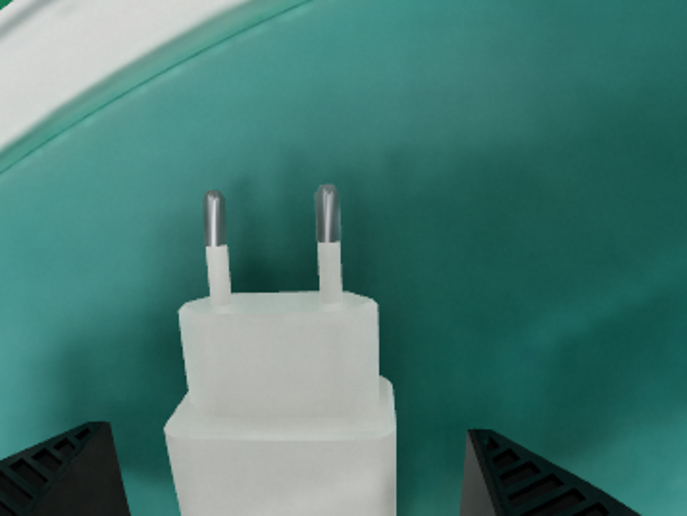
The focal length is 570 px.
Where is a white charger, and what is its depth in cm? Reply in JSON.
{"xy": [281, 443], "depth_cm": 8.7}
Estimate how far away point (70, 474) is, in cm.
7.9
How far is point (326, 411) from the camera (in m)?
0.092
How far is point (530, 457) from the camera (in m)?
0.086
